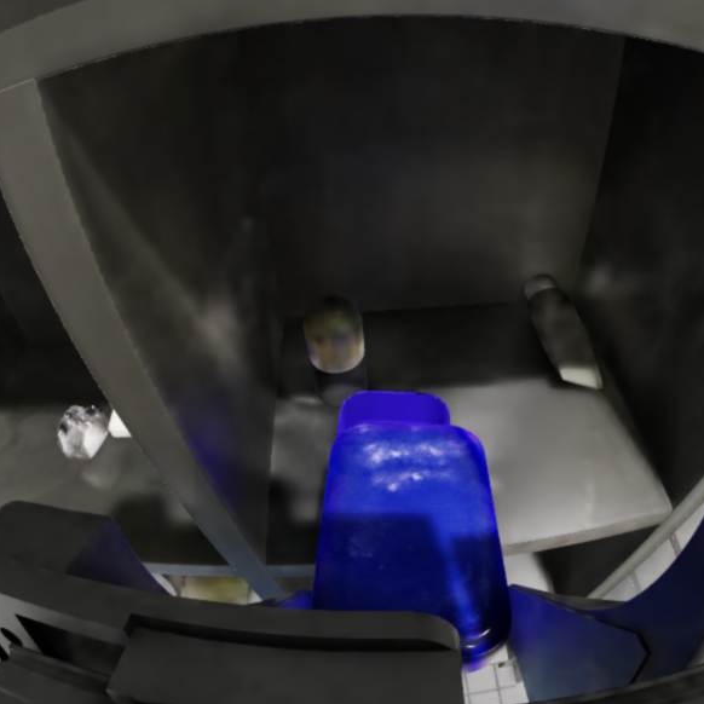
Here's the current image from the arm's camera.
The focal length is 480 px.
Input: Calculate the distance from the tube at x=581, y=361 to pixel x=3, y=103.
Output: 32.4 cm.
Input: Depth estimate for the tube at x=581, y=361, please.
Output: 29.8 cm.
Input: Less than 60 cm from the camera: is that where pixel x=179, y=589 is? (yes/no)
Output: Yes.
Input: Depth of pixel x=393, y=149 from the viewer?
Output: 28.2 cm.
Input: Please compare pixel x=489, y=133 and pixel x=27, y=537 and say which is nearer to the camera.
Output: Pixel x=27, y=537.
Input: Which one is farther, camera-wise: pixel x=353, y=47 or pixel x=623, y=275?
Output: Pixel x=623, y=275.
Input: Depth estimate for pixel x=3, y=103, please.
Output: 7.3 cm.
